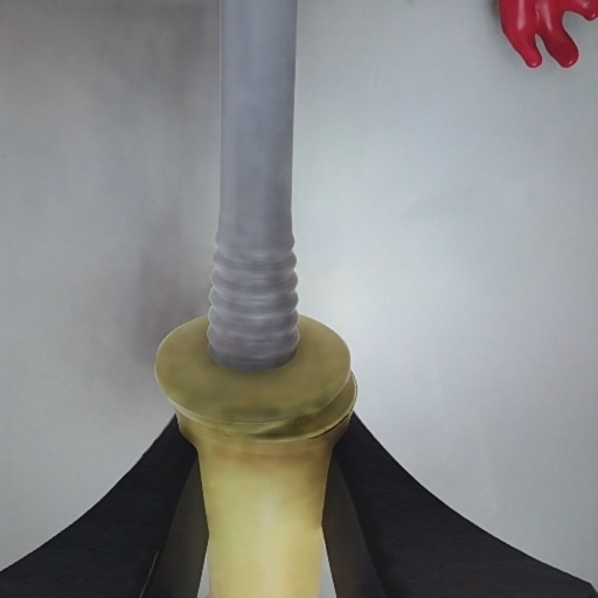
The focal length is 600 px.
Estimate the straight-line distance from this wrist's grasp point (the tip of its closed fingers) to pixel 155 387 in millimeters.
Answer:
136

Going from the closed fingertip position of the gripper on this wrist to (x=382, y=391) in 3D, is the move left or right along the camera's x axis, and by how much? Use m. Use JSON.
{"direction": "right", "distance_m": 0.044}

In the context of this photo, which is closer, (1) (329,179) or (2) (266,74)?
(2) (266,74)

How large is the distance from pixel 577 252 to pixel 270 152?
0.589 feet

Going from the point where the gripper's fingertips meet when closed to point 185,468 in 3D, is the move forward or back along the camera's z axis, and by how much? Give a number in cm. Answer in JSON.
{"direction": "back", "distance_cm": 2.9}

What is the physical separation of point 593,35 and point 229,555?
7.34 inches

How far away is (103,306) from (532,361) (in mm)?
179

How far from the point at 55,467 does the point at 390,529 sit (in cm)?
23.5

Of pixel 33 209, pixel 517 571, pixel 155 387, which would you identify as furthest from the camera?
pixel 155 387

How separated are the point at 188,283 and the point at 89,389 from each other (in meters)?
0.07

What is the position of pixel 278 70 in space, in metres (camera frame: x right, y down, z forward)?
(-0.003, -0.033, 0.085)

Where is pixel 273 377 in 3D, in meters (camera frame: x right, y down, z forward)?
(-0.004, 0.013, 0.099)

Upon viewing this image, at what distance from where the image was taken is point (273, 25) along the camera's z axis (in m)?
0.08

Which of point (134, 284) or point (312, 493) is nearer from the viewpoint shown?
point (312, 493)

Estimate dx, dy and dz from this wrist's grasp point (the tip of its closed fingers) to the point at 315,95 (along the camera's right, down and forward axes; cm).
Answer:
(1.3, -9.7, 6.7)

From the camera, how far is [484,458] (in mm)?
285

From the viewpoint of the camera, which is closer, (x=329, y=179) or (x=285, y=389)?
(x=285, y=389)

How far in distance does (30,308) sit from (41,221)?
0.04 m

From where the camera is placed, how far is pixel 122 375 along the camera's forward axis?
248mm

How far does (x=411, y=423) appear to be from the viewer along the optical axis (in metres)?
0.27

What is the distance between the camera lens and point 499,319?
0.799ft

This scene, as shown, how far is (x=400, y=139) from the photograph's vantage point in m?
0.20

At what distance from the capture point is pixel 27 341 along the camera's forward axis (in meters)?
0.24

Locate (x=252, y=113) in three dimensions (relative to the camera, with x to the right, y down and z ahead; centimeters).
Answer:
(-0.7, -2.7, 8.6)

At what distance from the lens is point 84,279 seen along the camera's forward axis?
224 millimetres

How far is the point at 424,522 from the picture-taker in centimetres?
8.0

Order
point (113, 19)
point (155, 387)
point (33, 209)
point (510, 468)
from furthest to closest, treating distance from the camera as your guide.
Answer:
point (510, 468) > point (155, 387) > point (33, 209) > point (113, 19)
